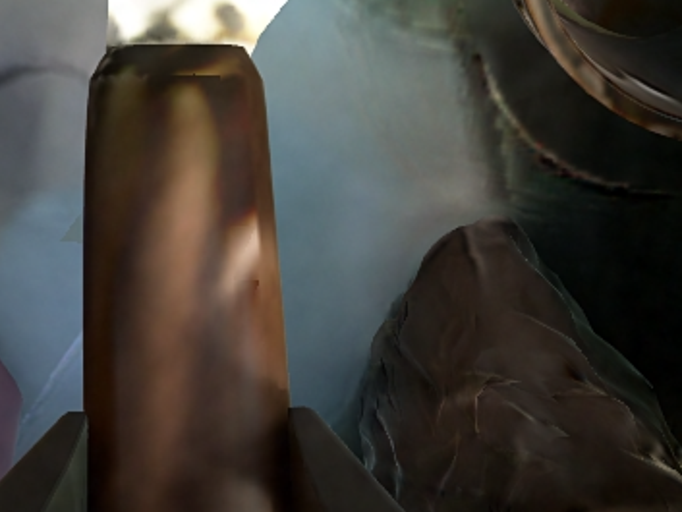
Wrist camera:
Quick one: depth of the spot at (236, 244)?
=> 110 mm or so.
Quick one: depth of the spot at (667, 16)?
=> 283 mm or so.
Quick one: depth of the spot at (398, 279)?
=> 400 mm or so.
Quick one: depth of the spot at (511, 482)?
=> 345 mm or so.
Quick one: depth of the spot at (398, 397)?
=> 392 mm or so.
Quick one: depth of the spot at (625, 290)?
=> 419 mm or so.
